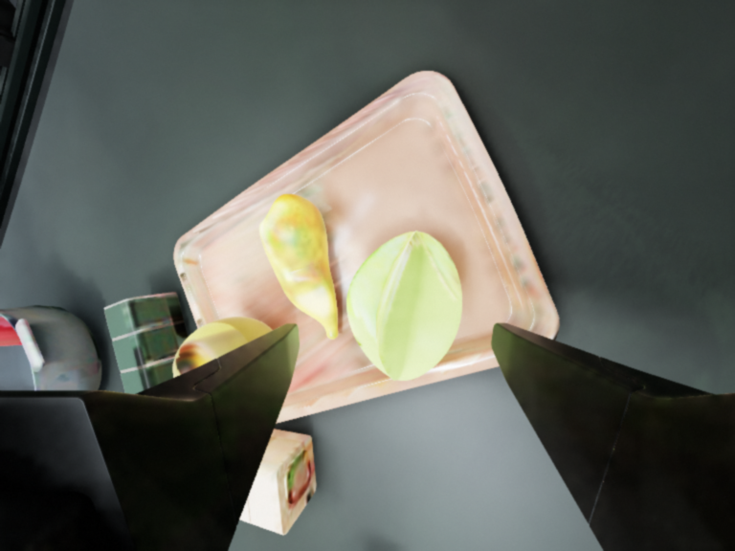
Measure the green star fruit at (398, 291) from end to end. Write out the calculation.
Real span ≈ 5.8 cm
Edges: (372, 252), (442, 357)
Span in pixels = √((442 − 372)² + (357 − 252)²) = 126 px
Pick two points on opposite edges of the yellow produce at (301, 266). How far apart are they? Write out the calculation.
Real span ≈ 3.1 cm
Edges: (274, 271), (329, 263)
Span in pixels = √((329 − 274)² + (271 − 263)²) = 56 px
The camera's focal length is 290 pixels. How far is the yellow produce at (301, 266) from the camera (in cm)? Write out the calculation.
Distance from the camera = focal length × real span ÷ span in pixels = 290 × 3.1 ÷ 56 = 16.1 cm
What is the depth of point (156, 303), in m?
0.214
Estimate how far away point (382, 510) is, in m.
0.179
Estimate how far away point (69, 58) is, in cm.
26.3
